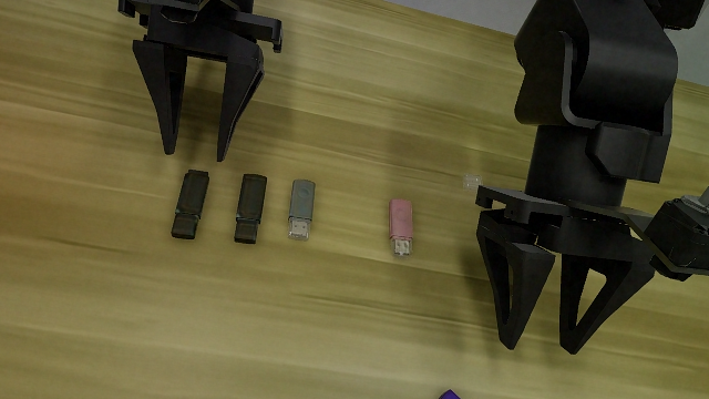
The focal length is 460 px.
In this image, which is closer: the pink usb drive seen at [397, 206] or the spot at pixel [582, 64]?
=> The spot at pixel [582, 64]
So how far away from us is the black usb drive seen at [256, 196] in this picture (cm)? Round it. Write numbers in words.
=> Thirty-six centimetres
Order the spot at pixel [698, 211] and the grey usb drive seen at [302, 188] by distance to the camera: which is closest?
=> The spot at pixel [698, 211]
how far away is the black usb drive seen at [256, 196] from the pink usb drive seen at [397, 206]
(in cm) Round it. Write numbers in words.
=> Twelve centimetres
How far is the spot at pixel [243, 207] from me, looking through this camera (cm)? Round it. Write numbers in words.
=> Thirty-six centimetres
Please tell me whether the spot at pixel [376, 198] or the spot at pixel [396, 93] is farther from the camera.
=> The spot at pixel [396, 93]
Estimate the camera's range to the spot at pixel [358, 295]. (in cm) Round it. Write numbers in words.
=> Thirty-five centimetres
